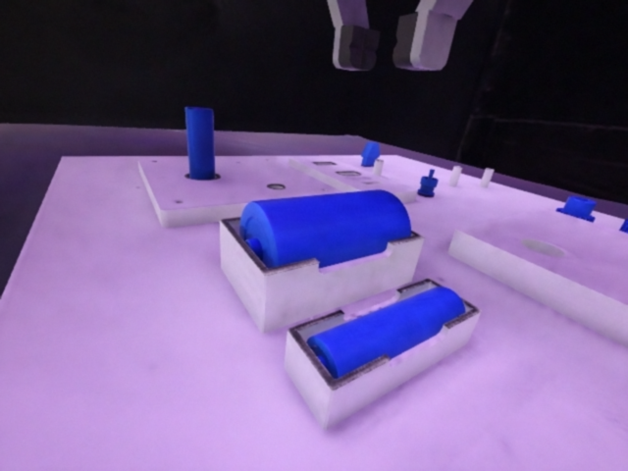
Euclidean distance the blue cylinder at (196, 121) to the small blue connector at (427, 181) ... 17.2 cm
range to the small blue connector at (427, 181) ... 23.3 cm
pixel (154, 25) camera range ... 78.0 cm
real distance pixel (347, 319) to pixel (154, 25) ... 100.9 cm
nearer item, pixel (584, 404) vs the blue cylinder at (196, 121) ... Pixel (584, 404)
